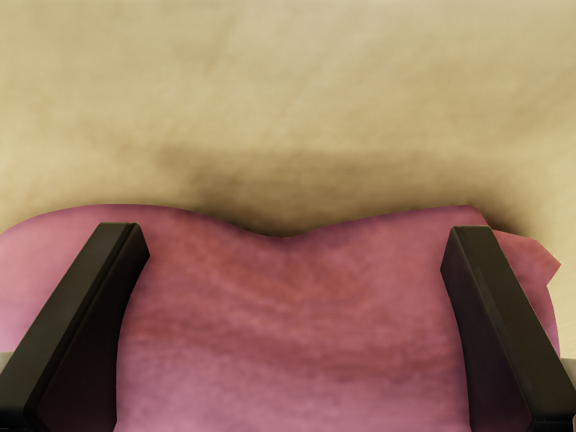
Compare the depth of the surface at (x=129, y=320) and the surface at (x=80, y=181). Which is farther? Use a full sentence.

Looking at the surface at (x=129, y=320) and the surface at (x=80, y=181), the one further back is the surface at (x=80, y=181).

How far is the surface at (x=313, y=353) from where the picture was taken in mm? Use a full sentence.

The distance from the camera to the surface at (x=313, y=353) is 74 mm.

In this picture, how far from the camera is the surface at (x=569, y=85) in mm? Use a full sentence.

The distance between the lens and the surface at (x=569, y=85) is 76 mm.

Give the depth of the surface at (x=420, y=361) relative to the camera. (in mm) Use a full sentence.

The surface at (x=420, y=361) sits 73 mm from the camera.

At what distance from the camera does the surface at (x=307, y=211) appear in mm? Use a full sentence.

The surface at (x=307, y=211) lies at roughly 105 mm from the camera.

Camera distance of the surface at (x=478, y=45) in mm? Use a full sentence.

From the lens, the surface at (x=478, y=45) is about 71 mm away.

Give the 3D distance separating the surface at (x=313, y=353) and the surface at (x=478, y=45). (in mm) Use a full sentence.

The vector from the surface at (x=313, y=353) to the surface at (x=478, y=45) has a length of 60 mm.

